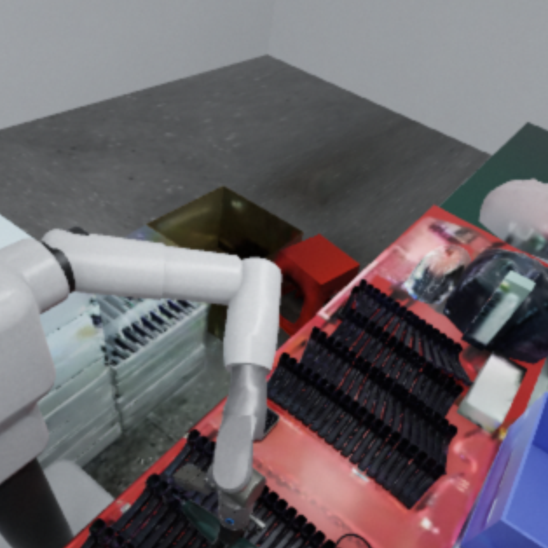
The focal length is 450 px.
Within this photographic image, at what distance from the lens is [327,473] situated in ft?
3.375

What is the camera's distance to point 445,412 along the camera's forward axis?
4.016 ft

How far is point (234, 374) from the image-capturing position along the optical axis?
696mm

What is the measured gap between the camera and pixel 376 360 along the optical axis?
53.10 inches

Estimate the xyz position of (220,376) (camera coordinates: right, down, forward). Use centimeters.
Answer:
(-26.7, 53.7, 212.2)

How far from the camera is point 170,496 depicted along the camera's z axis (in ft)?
2.955

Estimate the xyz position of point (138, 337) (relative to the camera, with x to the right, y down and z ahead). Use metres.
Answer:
(-0.516, 0.276, 1.672)

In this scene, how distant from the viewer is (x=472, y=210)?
2215 millimetres

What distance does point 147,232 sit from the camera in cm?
220.9

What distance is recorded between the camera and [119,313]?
1731 millimetres

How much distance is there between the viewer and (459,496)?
1044mm
